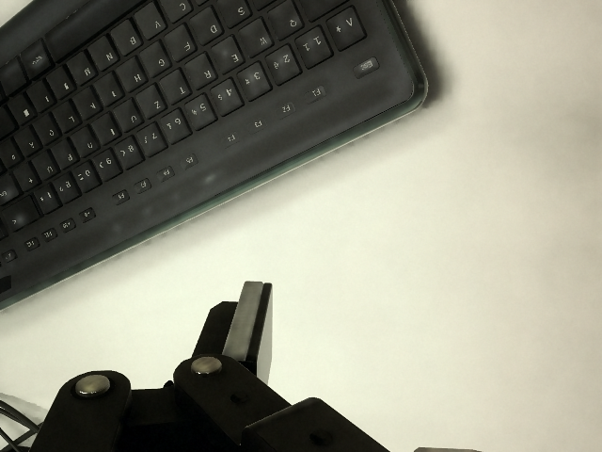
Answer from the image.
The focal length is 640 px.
1. the camera and the point at (404, 81) less than 72 cm apart? (Y/N)
Y
2. Does the point at (298, 65) fall at a range of less than 50 cm from the camera? (Y/N)
Y
3. Along the viewing direction, how far away is the point at (89, 179)?
~39 cm
